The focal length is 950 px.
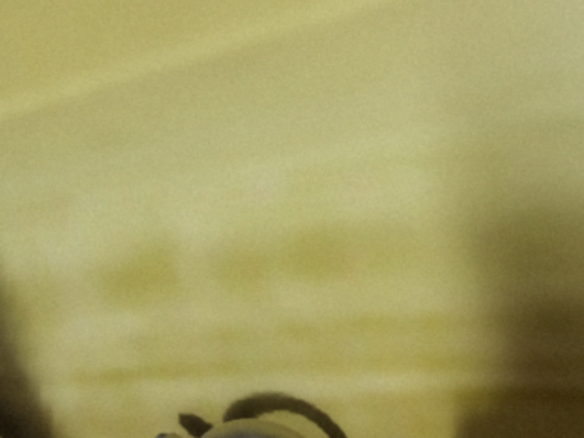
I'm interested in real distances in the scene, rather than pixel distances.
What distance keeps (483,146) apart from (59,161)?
0.067 meters

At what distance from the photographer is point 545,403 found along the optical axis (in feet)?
0.357

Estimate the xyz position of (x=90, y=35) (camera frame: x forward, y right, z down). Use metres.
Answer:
(0.129, -0.026, -0.024)

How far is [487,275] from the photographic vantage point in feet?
0.350

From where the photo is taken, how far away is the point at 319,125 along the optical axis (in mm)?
113

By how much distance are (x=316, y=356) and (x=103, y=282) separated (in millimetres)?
38

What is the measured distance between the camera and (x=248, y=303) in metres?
0.131

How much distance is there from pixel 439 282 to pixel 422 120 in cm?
2.0

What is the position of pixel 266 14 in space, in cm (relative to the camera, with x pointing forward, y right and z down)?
(11.1, -0.3, -2.3)

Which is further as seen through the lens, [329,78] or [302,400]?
[302,400]

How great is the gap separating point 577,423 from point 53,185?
0.082 meters

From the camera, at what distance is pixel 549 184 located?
0.098 meters

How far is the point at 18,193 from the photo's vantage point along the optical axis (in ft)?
0.492

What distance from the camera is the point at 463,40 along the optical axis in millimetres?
98

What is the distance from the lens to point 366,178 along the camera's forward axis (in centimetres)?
11.1
